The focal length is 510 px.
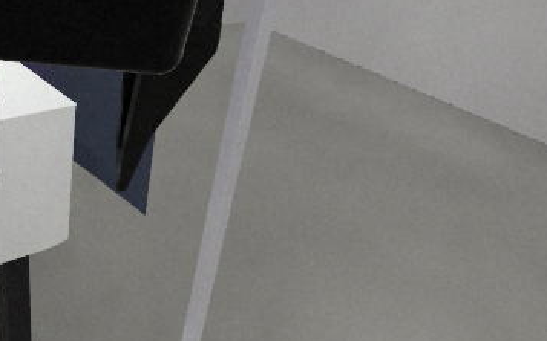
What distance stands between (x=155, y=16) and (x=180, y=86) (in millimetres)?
91

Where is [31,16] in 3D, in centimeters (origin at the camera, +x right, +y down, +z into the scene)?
(-3.0, -1.9, 6.2)

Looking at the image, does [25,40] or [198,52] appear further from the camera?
[198,52]

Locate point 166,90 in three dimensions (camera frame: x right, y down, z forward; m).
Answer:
(-0.033, -0.024, 0.156)

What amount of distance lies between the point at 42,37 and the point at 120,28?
0.010 m

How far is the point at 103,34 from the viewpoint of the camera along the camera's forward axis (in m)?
0.067

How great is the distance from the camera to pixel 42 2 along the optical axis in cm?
6.1

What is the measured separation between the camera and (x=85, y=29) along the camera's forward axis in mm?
65

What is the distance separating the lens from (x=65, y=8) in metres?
0.062

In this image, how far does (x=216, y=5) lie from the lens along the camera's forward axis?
141 millimetres

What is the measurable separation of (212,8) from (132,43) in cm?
7.7

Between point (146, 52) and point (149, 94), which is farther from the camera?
point (149, 94)

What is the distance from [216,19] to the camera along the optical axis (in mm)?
144

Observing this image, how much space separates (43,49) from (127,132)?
4.09 inches

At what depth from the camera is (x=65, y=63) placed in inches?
2.75

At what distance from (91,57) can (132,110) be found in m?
0.095

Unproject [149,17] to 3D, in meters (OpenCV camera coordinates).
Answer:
(-0.016, -0.020, 0.066)

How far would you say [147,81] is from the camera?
15.1cm

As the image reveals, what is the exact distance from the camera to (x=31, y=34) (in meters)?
0.064

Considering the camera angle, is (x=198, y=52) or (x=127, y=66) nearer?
(x=127, y=66)

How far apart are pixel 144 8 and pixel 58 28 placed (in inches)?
0.45
